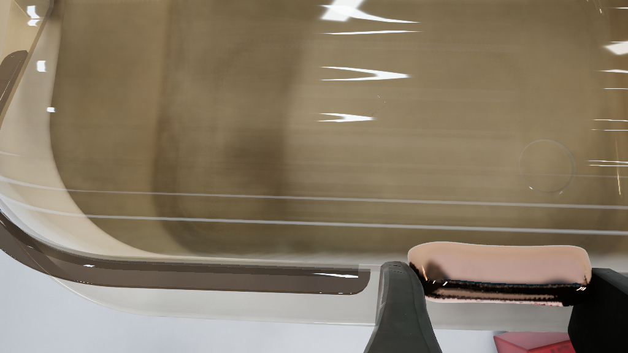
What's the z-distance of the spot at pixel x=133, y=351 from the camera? 11.5 in
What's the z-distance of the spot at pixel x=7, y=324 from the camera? 11.7 in
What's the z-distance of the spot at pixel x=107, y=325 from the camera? 11.6 in
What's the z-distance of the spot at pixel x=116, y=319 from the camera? 11.7 in
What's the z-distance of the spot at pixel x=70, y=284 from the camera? 6.5 in
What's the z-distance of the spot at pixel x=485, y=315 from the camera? 6.4 in
